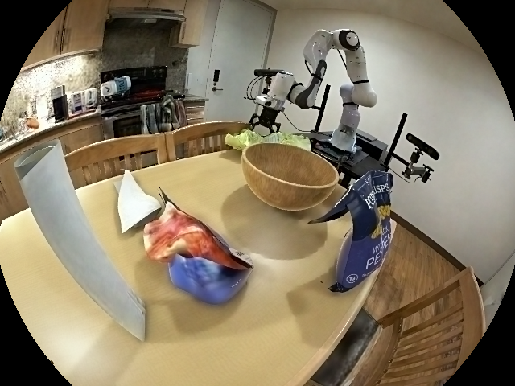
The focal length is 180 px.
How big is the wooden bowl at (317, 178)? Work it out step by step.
True span ≈ 23.5 cm
Edges: (241, 165), (333, 188)
Span in the image = √((333 − 241)² + (188 − 165)²) = 95 px
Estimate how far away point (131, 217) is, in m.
0.355
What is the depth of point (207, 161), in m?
0.689
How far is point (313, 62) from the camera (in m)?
0.642
